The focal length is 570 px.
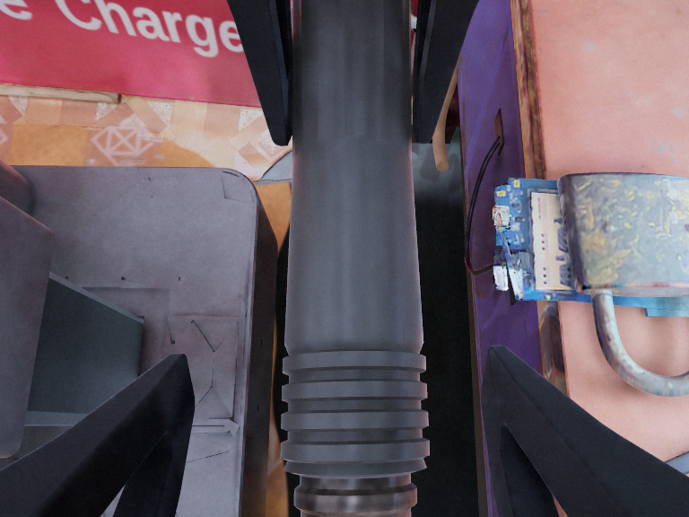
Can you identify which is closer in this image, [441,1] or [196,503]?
[441,1]

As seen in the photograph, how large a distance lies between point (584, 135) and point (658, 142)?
0.096 ft

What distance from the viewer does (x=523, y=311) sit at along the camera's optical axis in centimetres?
25.3

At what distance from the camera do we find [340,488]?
112mm

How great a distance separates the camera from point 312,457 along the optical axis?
0.112 metres

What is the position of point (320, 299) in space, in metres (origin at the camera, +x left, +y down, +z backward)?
(0.005, 0.009, -0.120)

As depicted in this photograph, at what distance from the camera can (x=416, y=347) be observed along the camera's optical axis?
0.124 m

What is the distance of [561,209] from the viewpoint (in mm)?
208

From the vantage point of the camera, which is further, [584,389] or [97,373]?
[97,373]

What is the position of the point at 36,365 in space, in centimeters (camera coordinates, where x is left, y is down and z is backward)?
(23.6, 8.2, -44.6)

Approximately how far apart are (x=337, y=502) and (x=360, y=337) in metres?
0.032

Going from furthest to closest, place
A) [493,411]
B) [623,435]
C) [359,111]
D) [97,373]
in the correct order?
[97,373] → [623,435] → [359,111] → [493,411]

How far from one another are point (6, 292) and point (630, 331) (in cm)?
36.9

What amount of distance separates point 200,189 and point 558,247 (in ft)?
1.884

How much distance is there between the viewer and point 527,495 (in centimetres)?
9.3

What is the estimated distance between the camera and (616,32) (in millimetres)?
234

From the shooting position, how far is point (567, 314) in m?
0.201

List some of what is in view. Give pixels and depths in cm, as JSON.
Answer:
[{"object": "dark grey tool handle", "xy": [368, 84], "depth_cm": 13.3}, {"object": "weathered padlock", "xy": [651, 232], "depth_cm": 18.7}]
